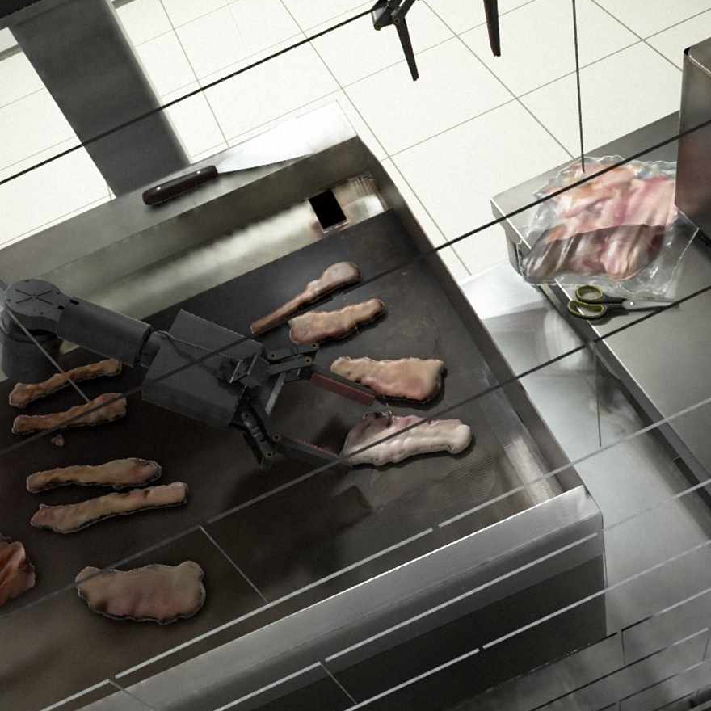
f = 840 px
The range from the camera to the metal spatula at (282, 139) is 1143 mm.
As the crow flies, the metal spatula at (282, 139) to the raw bacon slices at (629, 216) is 515 mm.
The real-world distance between the surface at (458, 494) and the surface at (555, 651) is approximately 232 mm.
From where the picture was taken, the raw bacon slices at (629, 216) is about 1230 mm away.
The estimated depth of the surface at (465, 590) from the camera is 716 mm.
Between the surface at (555, 651) and the surface at (77, 109), the one lying at greater depth is the surface at (77, 109).
As the crow flies, the surface at (465, 590) to the surface at (544, 650) is 237 mm.
